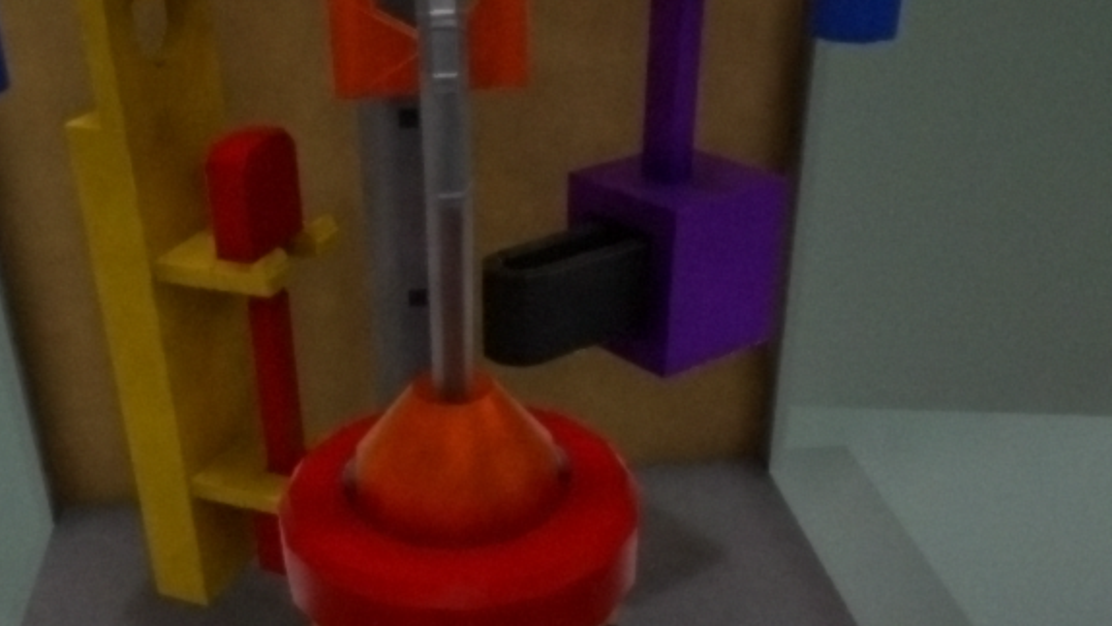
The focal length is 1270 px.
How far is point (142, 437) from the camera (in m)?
0.246
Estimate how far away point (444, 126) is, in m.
0.112
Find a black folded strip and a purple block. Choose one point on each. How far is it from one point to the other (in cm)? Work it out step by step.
Black folded strip: at (541, 301), depth ≈ 22.9 cm
Purple block: at (725, 262), depth ≈ 24.3 cm
Difference in the image plane ≈ 3.7 cm
Depth difference = 24.3 - 22.9 = 1.4 cm
Distance = √(difference in the image plane² + depth difference²) = √(3.7² + 1.4²) = 4.0 cm
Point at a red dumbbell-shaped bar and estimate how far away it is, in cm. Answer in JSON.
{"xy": [252, 214], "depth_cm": 21.7}
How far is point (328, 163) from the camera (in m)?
0.291
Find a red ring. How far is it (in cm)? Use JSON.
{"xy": [452, 603], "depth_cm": 13.2}
